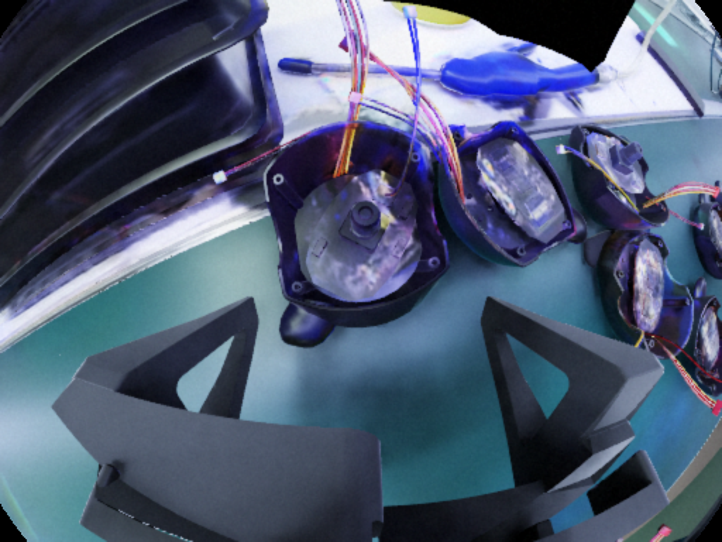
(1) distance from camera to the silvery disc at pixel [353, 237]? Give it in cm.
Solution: about 12.7 centimetres
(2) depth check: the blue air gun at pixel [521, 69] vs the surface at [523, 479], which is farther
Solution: the blue air gun at pixel [521, 69]
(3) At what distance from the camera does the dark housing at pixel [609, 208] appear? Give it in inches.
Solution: about 5.3 inches
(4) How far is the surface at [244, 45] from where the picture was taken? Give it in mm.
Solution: about 108 millimetres
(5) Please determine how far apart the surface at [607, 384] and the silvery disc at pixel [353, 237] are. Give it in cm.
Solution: about 10.7 centimetres
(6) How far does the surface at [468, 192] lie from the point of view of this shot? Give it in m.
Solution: about 0.153 metres
